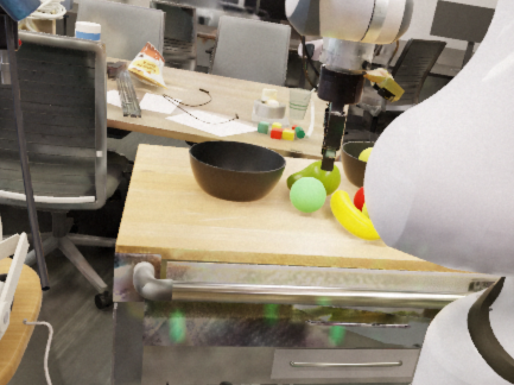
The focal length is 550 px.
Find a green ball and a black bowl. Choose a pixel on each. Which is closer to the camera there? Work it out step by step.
Green ball: pixel (305, 199), depth ≈ 89.7 cm
Black bowl: pixel (214, 162), depth ≈ 102.4 cm
Comparison: 89.7 < 102.4
Closer: green ball
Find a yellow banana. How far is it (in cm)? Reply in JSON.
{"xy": [340, 203], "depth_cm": 90.6}
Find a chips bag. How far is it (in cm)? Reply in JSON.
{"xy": [143, 70], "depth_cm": 236.5}
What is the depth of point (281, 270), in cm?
79.0
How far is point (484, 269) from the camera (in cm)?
35.1
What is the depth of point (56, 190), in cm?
183.5
